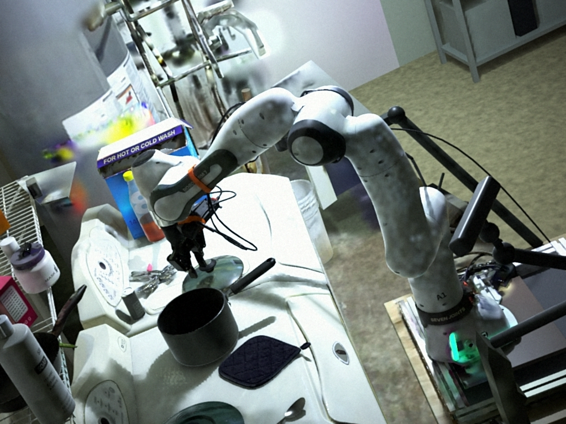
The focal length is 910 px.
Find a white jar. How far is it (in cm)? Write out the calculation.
Pixel: (37, 274)
Edges: (20, 284), (55, 264)
Size in the image = √((55 - 20)² + (284 - 264)²) = 40 px
True size ≈ 9.7 cm
Distance = focal length · true size / size in the image = 910 · 9.7 / 40 = 220.7 cm
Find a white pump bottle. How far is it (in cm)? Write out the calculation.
Pixel: (29, 375)
Edges: (16, 387), (51, 364)
Size in the image = √((51 - 16)² + (387 - 364)²) = 42 px
True size ≈ 7.8 cm
Distance = focal length · true size / size in the image = 910 · 7.8 / 42 = 169.0 cm
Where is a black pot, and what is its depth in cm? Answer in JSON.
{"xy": [195, 314], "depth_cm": 243.5}
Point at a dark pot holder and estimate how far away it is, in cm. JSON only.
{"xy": [239, 370], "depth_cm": 223.0}
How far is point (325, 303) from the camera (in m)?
2.47
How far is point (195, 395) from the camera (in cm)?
222.1
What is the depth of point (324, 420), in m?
2.02
